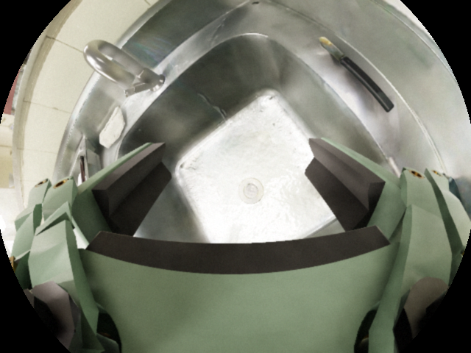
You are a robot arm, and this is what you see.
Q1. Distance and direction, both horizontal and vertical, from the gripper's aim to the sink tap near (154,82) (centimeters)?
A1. 19 to the left / 9 up

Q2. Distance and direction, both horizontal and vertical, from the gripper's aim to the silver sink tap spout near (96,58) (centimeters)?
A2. 19 to the left / 12 up

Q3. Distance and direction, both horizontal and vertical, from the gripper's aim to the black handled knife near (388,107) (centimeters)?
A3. 23 to the right / 5 up

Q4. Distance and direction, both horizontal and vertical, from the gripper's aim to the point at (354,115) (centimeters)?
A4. 18 to the right / 3 up

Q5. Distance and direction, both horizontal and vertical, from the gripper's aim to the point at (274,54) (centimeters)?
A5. 8 to the right / 14 up

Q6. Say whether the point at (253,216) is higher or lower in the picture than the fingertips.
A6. lower

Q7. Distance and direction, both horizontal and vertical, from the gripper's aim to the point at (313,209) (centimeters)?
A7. 23 to the right / 26 down

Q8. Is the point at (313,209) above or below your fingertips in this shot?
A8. below

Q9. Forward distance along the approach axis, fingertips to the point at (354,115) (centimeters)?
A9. 12

